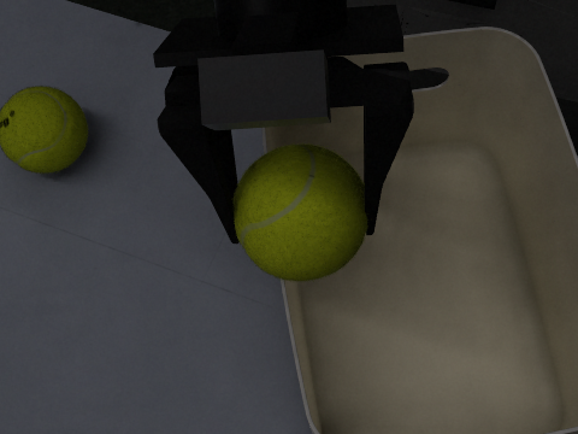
<question>How far does the camera sit from the surface at (x=237, y=216)? [cm]</question>
<answer>39.5</answer>
<question>At what distance from the camera does the surface at (x=122, y=148) appear? [cm]</question>
<answer>68.6</answer>
<question>What's the distance from my viewpoint to the surface at (x=60, y=228)? [cm]</question>
<answer>65.9</answer>
